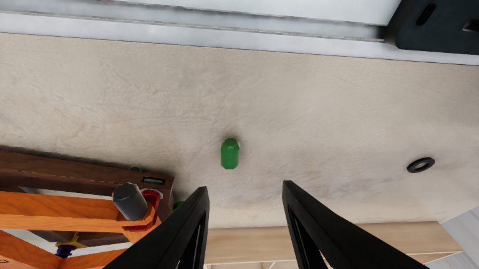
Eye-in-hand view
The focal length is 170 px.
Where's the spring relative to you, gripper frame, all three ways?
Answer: 24.4 cm to the left, 18.2 cm down and 8.5 cm forward.
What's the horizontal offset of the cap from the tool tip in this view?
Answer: 0.8 cm to the left.
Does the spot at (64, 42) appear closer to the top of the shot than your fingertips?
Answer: Yes.
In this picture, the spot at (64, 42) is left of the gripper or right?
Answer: Left.
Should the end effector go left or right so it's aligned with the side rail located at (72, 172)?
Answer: Left.
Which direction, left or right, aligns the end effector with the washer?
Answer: Right.
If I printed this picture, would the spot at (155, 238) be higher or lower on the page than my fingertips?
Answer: Lower.
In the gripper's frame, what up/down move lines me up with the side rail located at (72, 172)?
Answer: 2.2 cm down.
